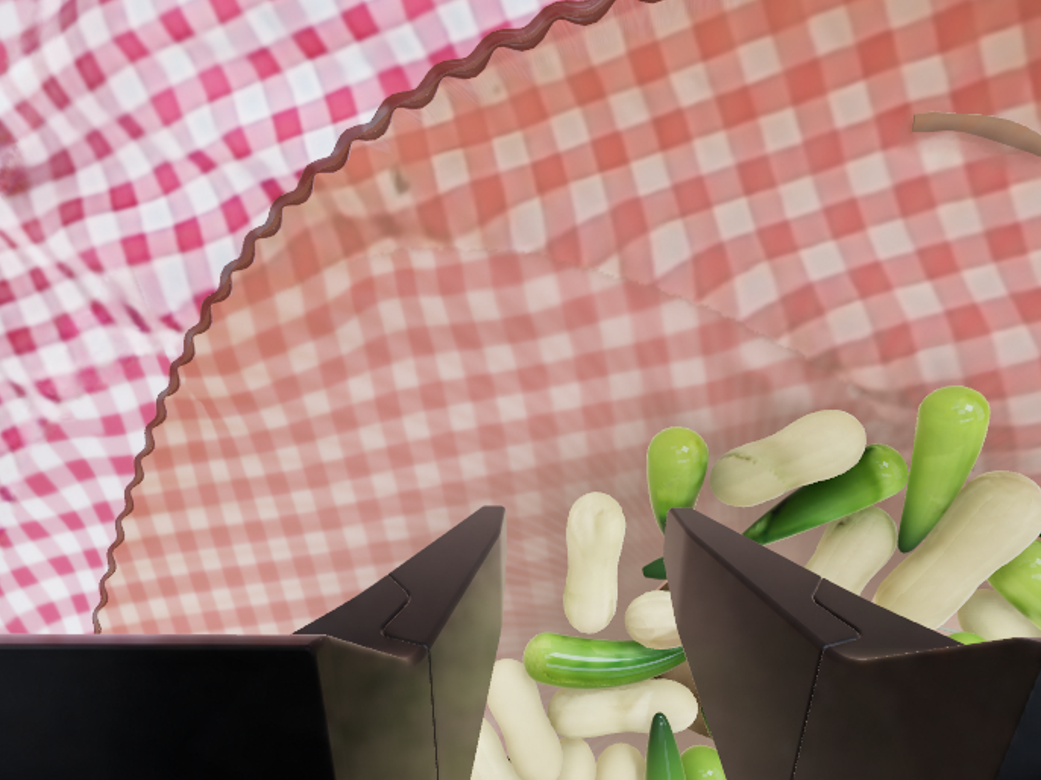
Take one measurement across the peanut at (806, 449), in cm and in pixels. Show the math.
Actual size ≈ 3.6 cm
Endpoints: (710, 485), (864, 429)
Size in pixels = √((864 − 710)² + (485 − 429)²) = 164 px
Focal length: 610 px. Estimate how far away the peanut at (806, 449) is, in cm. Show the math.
Distance = focal length × actual size ÷ size in pixels = 610 × 3.6 ÷ 164 = 13.4 cm
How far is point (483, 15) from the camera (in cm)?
14.4
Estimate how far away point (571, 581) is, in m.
0.164
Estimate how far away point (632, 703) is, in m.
0.173
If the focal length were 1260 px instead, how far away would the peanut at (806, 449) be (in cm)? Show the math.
Distance = focal length × actual size ÷ size in pixels = 1260 × 3.6 ÷ 164 = 27.7 cm
